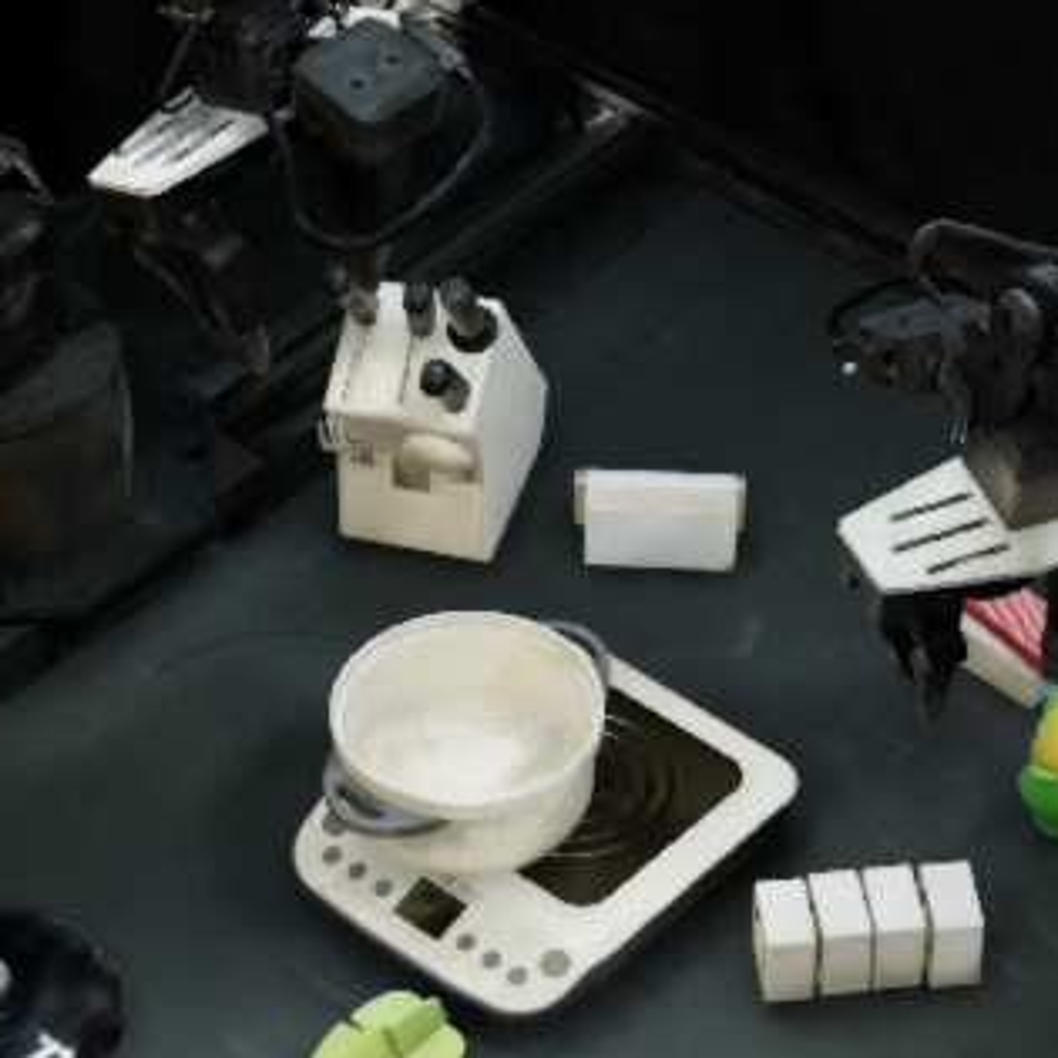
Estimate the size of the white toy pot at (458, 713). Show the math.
True size ~ 11.4 cm
Edges: (329, 725), (593, 760)
Size in pixels = sqrt((593 - 329)**2 + (760 - 725)**2) = 266 px
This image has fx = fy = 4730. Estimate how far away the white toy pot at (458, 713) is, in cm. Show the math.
Depth = focal length * true size / size in pixels = 4730 * 11.4 / 266 = 202.7 cm
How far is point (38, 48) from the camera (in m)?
2.321
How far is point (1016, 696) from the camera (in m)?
2.106
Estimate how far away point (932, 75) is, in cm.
224.9
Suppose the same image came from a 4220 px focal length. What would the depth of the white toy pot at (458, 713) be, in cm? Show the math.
Depth = focal length * true size / size in pixels = 4220 * 11.4 / 266 = 180.9 cm
